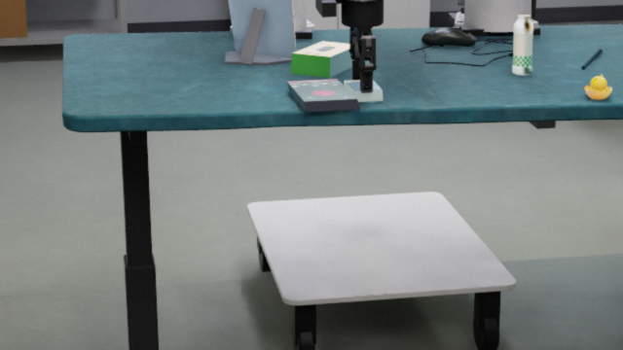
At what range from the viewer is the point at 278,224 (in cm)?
344.2

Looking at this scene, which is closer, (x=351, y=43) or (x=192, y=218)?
(x=351, y=43)

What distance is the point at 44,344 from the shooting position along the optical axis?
3175 mm

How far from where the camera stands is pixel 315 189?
14.150ft

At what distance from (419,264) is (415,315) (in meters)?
0.219

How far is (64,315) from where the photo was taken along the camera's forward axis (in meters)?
3.341

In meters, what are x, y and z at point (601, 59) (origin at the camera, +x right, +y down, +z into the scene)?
(0.584, -0.233, 2.700)

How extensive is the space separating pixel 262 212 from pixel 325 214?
0.550 ft

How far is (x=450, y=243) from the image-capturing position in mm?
3298

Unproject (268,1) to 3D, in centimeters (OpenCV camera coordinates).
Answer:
(-8.7, -34.7, 267.5)

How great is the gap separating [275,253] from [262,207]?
1.145ft

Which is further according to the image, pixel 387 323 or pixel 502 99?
pixel 387 323

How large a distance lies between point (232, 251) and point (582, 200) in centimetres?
115.7

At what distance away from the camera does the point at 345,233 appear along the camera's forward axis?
3369 mm

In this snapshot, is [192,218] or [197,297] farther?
[192,218]

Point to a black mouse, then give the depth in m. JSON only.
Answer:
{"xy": [442, 39], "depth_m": 2.808}

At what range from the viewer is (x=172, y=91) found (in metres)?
2.457

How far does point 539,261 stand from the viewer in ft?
12.095
